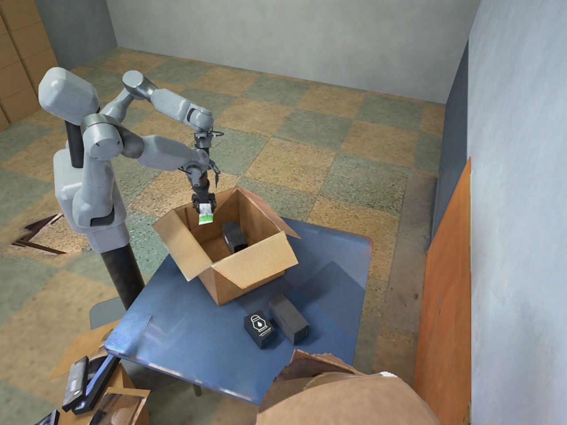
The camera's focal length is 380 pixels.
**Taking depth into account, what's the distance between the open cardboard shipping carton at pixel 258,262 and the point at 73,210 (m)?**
0.68 meters

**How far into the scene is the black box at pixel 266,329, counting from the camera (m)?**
1.51 meters

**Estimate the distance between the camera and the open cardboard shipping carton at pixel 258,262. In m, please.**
1.51 meters

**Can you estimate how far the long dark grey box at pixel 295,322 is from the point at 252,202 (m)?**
0.58 meters

